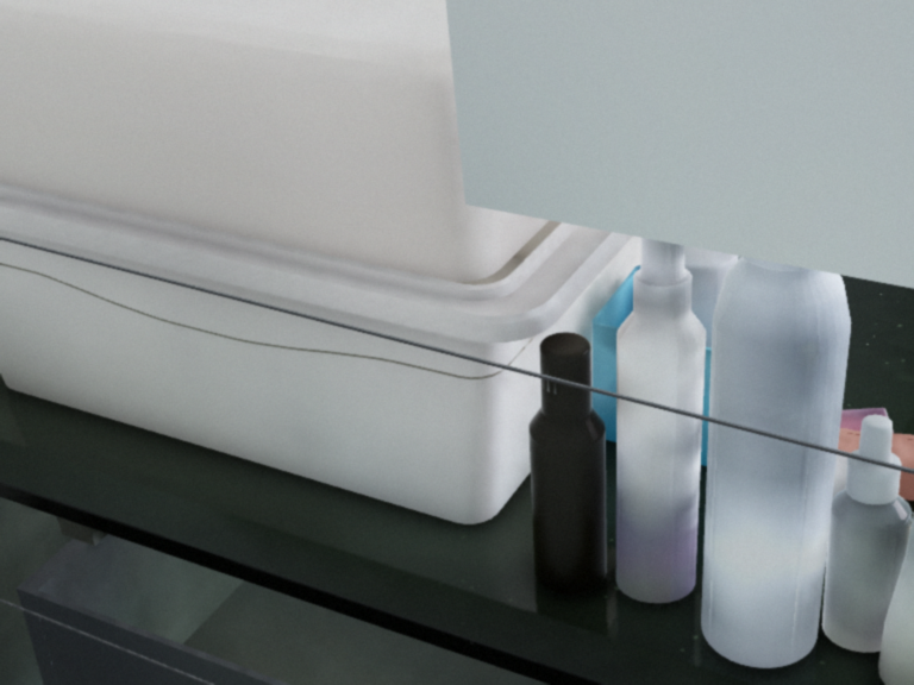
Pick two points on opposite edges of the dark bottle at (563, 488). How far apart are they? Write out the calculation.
True size ≈ 3.4 cm
Endpoints: (531, 489), (605, 488)
Apparent size = sqrt((605 - 531)^2 + (489 - 488)^2) = 74 px
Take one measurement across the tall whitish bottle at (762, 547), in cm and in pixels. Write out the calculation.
True size ≈ 5.1 cm
Endpoints: (704, 541), (825, 555)
Apparent size = sqrt((825 - 704)^2 + (555 - 541)^2) = 122 px
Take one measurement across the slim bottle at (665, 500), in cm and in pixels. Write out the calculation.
True size ≈ 3.7 cm
Endpoints: (616, 500), (698, 500)
Apparent size = 698 - 616 = 82 px
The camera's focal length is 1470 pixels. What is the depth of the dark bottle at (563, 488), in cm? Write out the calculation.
Depth = focal length * true size / apparent size = 1470 * 3.4 / 74 = 67.5 cm
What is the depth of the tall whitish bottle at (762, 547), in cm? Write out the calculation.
Depth = focal length * true size / apparent size = 1470 * 5.1 / 122 = 61.5 cm
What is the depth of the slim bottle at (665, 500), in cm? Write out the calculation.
Depth = focal length * true size / apparent size = 1470 * 3.7 / 82 = 66.3 cm
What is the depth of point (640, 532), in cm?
67.3
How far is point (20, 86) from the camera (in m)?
0.73
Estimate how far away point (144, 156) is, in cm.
71.1
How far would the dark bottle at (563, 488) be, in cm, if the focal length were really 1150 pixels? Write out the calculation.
Depth = focal length * true size / apparent size = 1150 * 3.4 / 74 = 52.8 cm
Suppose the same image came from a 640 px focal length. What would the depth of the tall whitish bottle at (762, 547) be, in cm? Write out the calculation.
Depth = focal length * true size / apparent size = 640 * 5.1 / 122 = 26.8 cm
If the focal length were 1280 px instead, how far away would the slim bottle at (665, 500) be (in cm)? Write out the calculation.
Depth = focal length * true size / apparent size = 1280 * 3.7 / 82 = 57.8 cm
